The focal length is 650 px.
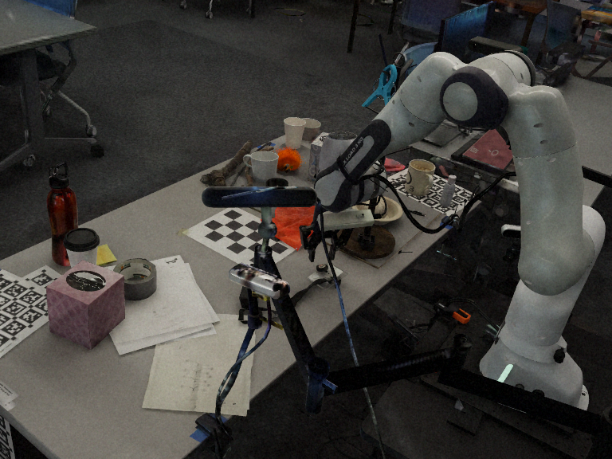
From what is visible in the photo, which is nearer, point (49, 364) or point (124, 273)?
point (49, 364)

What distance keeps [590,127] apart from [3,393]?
100.63 inches

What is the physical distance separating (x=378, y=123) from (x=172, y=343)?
0.653 metres

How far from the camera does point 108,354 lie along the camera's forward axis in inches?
54.63

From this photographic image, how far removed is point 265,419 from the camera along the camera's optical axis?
2231 mm

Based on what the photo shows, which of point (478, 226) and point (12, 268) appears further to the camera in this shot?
point (478, 226)

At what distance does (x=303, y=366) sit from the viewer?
837mm

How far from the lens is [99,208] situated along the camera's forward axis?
10.599ft

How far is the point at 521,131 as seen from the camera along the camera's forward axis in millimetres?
1119

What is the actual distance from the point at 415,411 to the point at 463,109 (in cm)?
59.9

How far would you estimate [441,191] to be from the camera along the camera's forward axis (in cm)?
218.6

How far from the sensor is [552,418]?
900 mm

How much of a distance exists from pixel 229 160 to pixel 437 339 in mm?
1035

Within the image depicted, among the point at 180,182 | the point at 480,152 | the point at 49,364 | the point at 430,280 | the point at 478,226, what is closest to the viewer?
the point at 49,364

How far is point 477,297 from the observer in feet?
5.386

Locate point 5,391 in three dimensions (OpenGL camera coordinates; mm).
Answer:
(-588, -317, -1271)

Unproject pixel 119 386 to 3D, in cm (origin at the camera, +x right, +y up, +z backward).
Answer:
(-37.6, -31.8, -131.5)
